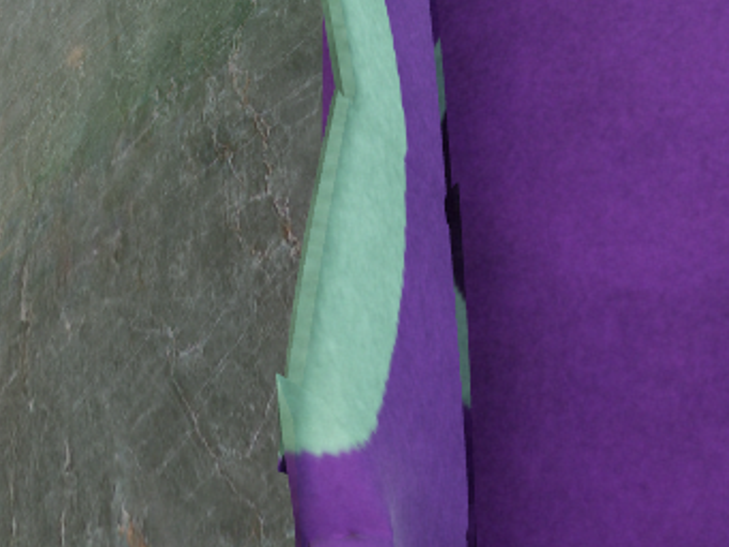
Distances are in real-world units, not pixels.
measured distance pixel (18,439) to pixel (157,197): 12.1 cm.
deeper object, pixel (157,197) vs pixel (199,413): Pixel (157,197).
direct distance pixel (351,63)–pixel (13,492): 26.0 cm.
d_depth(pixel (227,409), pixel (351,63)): 11.3 cm.
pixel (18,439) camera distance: 33.9 cm.
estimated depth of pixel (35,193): 41.8 cm.
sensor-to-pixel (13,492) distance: 32.6 cm.
